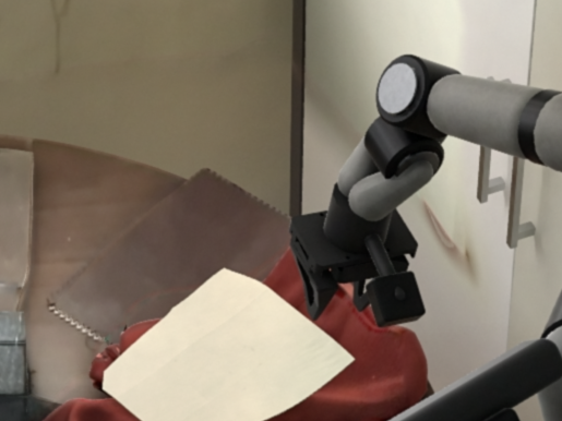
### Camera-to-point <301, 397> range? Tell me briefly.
Around 3.24 m.

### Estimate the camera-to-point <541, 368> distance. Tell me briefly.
It's about 2.54 m away.

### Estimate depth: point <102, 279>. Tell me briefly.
3.44 m.

